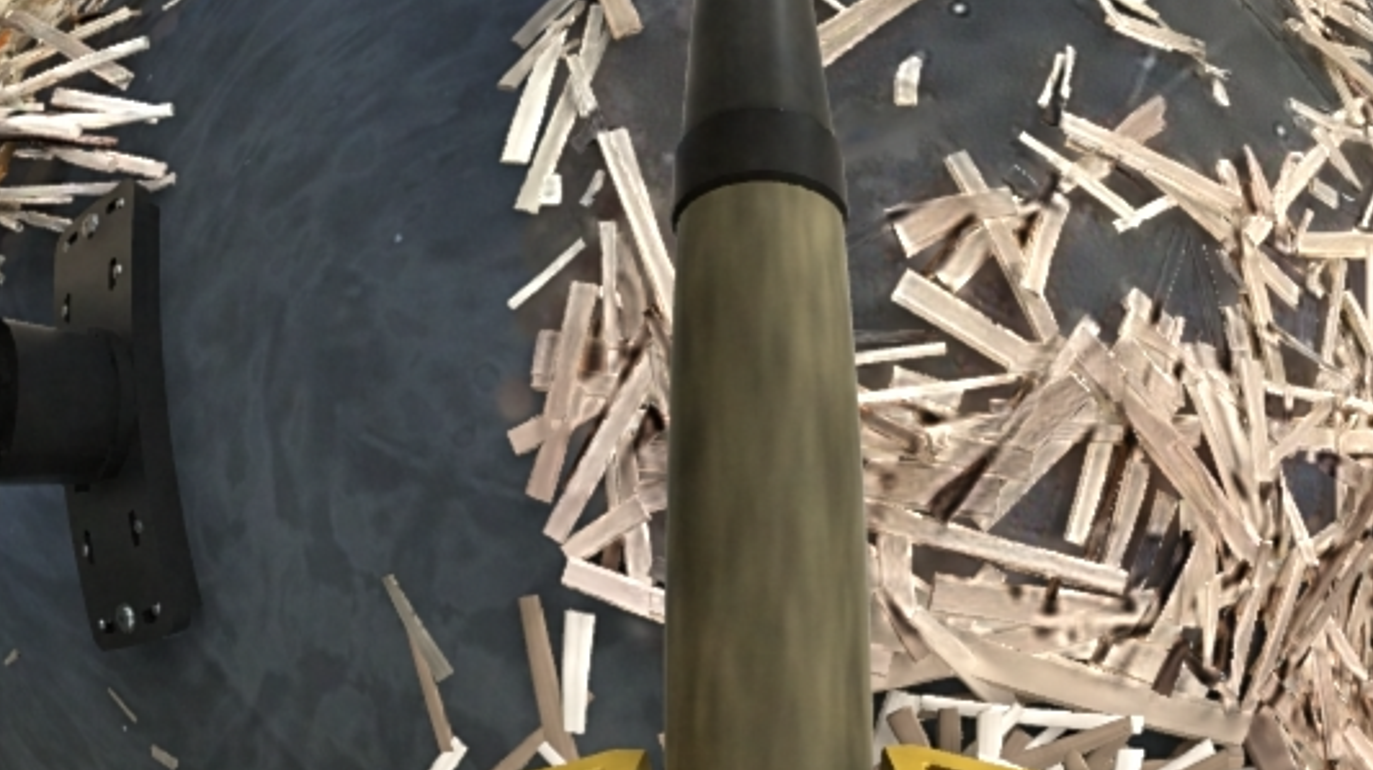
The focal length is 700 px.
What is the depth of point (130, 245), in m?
0.198
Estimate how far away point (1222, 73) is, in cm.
20.7
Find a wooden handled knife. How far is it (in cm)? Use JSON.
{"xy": [779, 449], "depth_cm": 8.3}
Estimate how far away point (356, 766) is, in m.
0.213
